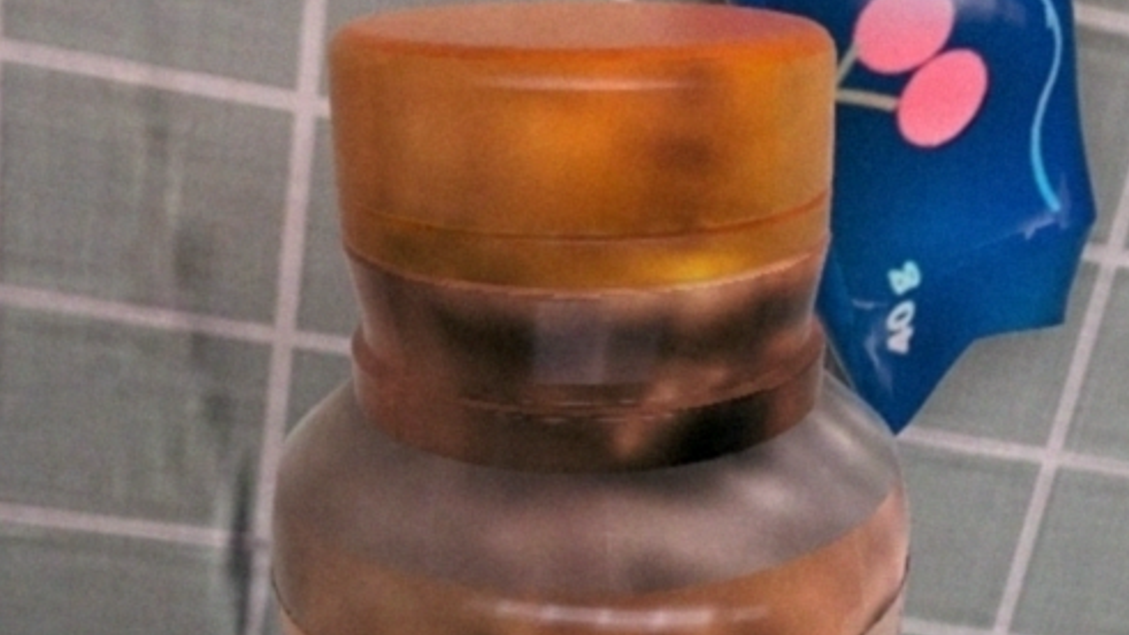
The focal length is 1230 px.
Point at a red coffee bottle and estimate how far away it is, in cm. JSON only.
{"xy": [700, 537], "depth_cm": 8.4}
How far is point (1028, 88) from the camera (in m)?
0.18
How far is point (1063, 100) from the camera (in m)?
0.19
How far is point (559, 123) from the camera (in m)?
0.07
